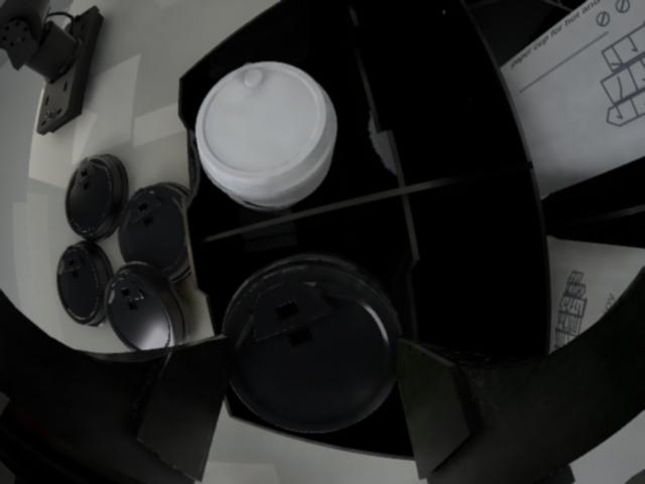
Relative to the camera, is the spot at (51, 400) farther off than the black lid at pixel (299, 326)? no
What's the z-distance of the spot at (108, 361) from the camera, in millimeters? 44
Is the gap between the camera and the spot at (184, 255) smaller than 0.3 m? yes
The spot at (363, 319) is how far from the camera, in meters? 0.116
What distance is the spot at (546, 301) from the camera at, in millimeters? 84
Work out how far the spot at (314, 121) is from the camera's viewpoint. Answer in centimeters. 14.8
